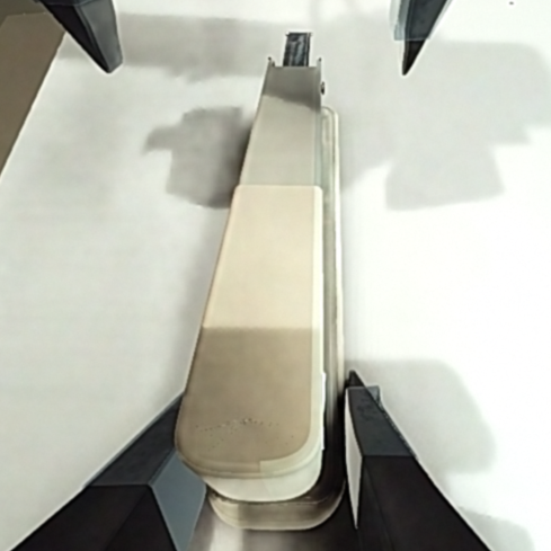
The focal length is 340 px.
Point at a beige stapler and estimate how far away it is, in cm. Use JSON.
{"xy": [274, 259], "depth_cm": 7.5}
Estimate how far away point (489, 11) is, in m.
0.22
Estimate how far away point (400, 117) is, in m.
0.17
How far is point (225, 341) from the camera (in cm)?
6.4
